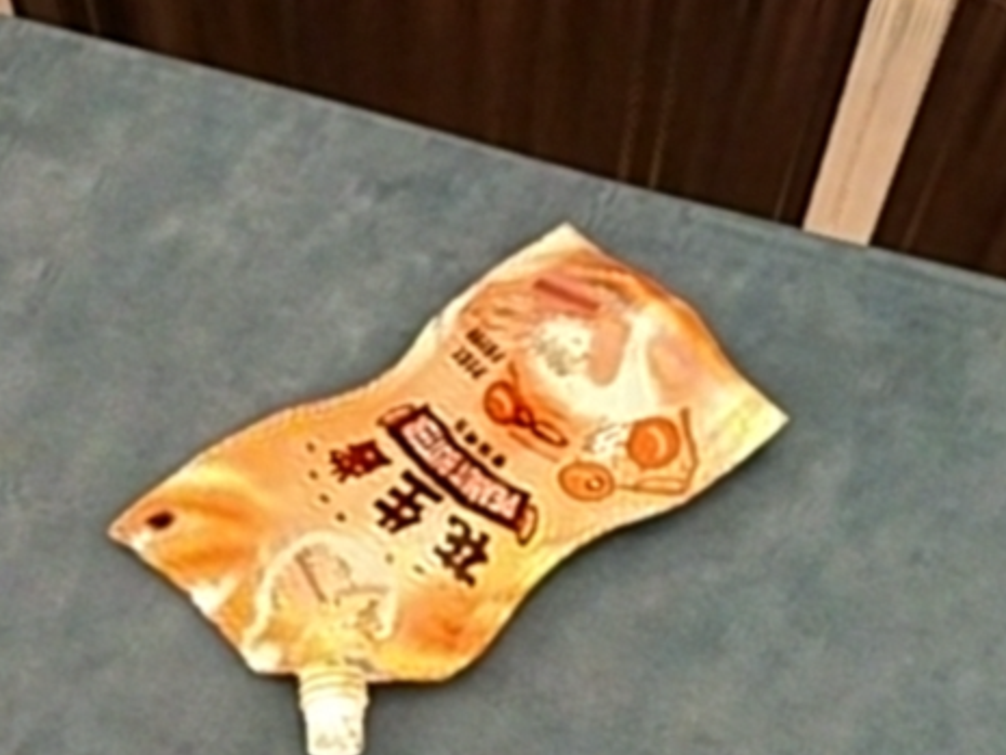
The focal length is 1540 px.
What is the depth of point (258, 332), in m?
0.520
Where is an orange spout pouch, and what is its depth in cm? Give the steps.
Location: (498, 466)
Edge pixels: (228, 637), (681, 301)
Size in pixels = √((681 − 228)² + (637 − 301)²) = 564 px
Real size ≈ 17.9 cm
Depth = focal length × real size ÷ size in pixels = 1540 × 17.9 ÷ 564 = 48.9 cm
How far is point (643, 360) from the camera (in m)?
0.497
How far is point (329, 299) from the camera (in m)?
0.531
